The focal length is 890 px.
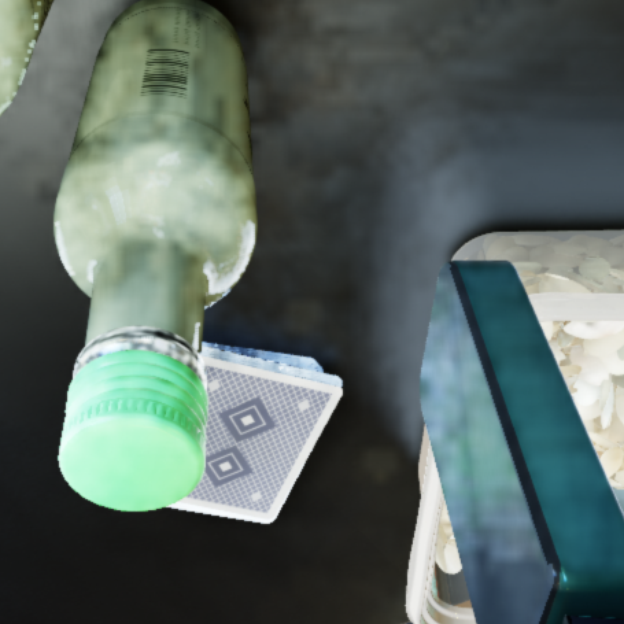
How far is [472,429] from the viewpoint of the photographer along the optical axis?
83 millimetres

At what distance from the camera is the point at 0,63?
0.542ft

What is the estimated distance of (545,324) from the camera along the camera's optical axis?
305 millimetres

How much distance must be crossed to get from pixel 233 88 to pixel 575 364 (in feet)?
0.58

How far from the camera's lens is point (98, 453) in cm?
14.9

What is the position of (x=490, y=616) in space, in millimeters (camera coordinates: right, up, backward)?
(15, -25, -80)

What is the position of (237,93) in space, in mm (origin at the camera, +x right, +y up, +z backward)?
(-20, 59, -232)

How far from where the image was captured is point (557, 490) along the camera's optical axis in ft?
0.23

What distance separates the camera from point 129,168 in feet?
0.61

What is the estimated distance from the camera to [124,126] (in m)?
0.20

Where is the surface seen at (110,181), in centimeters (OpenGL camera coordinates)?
(-4.3, 2.8, -18.5)

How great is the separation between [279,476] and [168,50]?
0.22 metres

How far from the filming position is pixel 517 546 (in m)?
0.07

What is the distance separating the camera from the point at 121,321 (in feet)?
0.54
